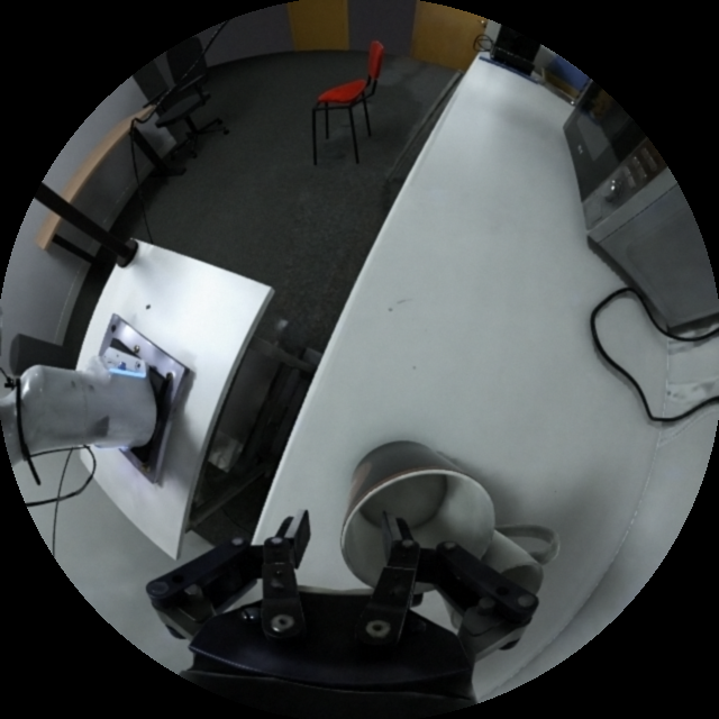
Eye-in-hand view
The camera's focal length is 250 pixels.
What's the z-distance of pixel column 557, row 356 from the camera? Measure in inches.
8.4 in
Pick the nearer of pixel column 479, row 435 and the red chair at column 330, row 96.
pixel column 479, row 435
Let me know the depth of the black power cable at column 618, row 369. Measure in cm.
19.4 cm
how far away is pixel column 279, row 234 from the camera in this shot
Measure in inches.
47.6 in
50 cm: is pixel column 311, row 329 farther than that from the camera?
yes
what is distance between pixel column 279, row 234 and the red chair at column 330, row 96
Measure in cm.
91.5 cm
